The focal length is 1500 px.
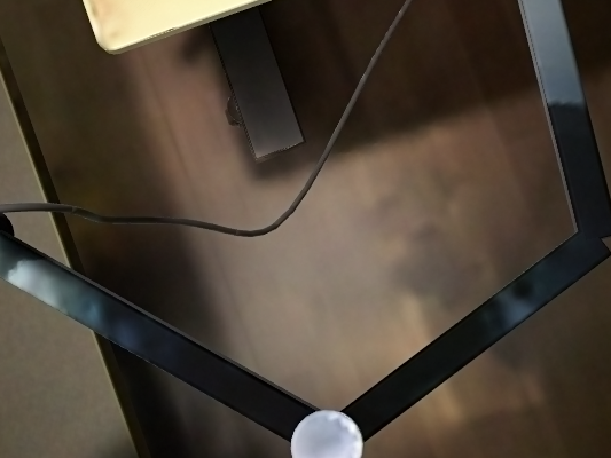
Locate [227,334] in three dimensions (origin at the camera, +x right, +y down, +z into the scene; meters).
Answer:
(-0.113, 0.153, 2.168)

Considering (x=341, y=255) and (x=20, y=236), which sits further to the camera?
(x=341, y=255)

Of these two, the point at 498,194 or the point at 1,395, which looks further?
the point at 498,194

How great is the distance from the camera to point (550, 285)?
2.713 ft

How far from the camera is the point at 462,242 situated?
2.15 metres

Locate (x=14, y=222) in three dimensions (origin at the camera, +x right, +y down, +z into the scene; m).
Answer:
(-0.248, -0.005, 1.279)

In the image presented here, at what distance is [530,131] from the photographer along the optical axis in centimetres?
215.3

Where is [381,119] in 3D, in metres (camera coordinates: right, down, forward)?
(0.110, -0.159, 2.176)

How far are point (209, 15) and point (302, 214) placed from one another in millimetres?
844

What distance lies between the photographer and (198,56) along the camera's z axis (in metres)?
2.21

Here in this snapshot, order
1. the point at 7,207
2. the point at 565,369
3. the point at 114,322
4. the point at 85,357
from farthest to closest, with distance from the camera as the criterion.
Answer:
1. the point at 565,369
2. the point at 85,357
3. the point at 114,322
4. the point at 7,207

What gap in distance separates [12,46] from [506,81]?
2.411 ft

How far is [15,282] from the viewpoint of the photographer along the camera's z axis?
2.703 feet

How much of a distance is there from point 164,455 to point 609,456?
633mm

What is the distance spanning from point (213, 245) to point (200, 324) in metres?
0.12

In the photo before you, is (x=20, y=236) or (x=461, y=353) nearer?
(x=461, y=353)

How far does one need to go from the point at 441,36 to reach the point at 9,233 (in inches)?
55.23

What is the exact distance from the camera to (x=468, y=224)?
214.9cm

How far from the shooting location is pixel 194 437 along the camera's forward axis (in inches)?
84.98

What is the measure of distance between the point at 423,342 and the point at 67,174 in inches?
22.81

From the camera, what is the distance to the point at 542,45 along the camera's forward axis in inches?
32.99

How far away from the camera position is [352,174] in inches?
85.52

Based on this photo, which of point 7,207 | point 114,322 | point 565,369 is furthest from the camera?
point 565,369
